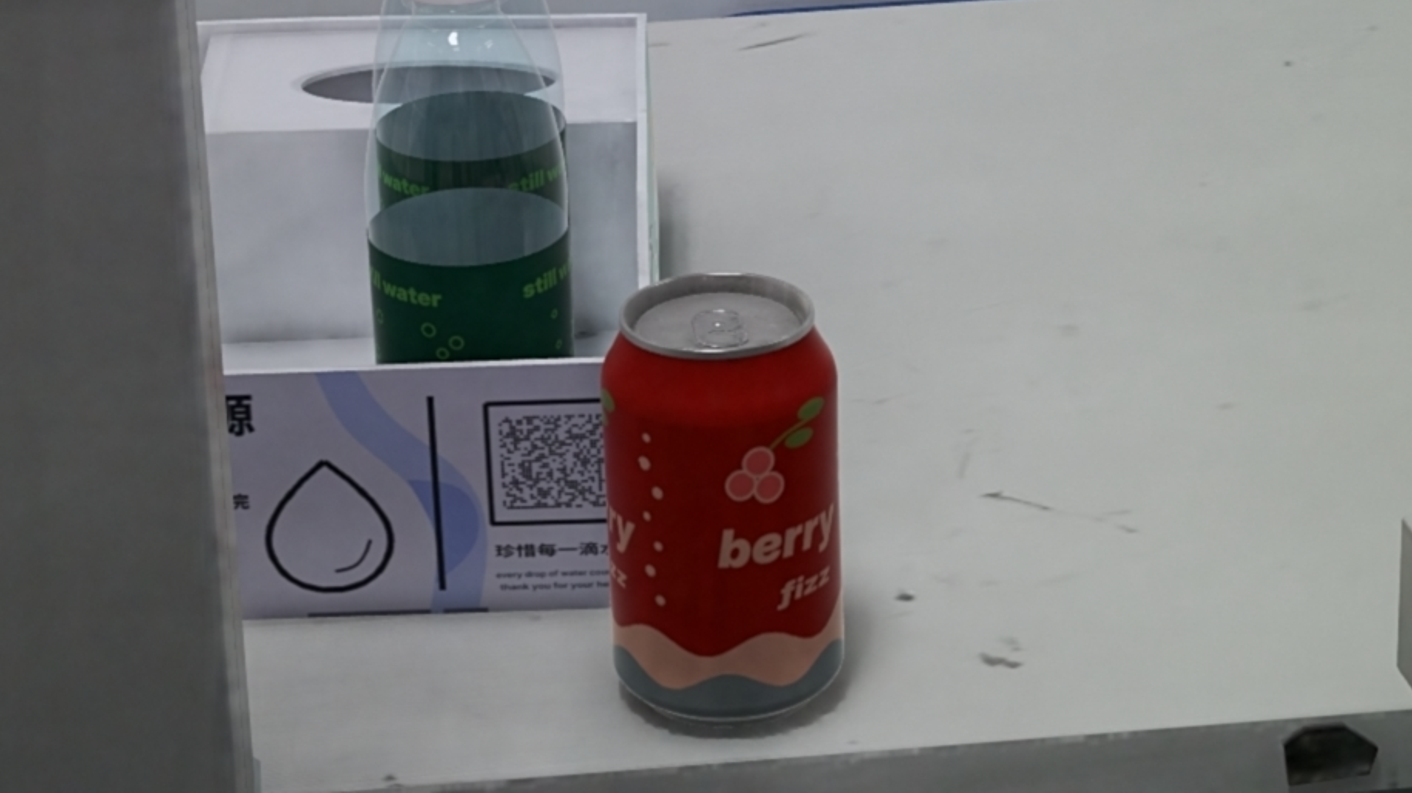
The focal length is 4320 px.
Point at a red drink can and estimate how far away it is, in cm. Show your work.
Location: (722, 352)
Opposite edges: (716, 271), (727, 728)
Span in the image = sqrt((727 - 716)**2 + (728 - 271)**2) = 457 px
Physical span ~ 12.7 cm
Depth = focal length * physical span / span in the image = 4320 * 12.7 / 457 = 120.1 cm
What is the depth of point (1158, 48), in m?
1.70
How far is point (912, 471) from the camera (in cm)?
135.5
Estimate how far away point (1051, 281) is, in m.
1.49
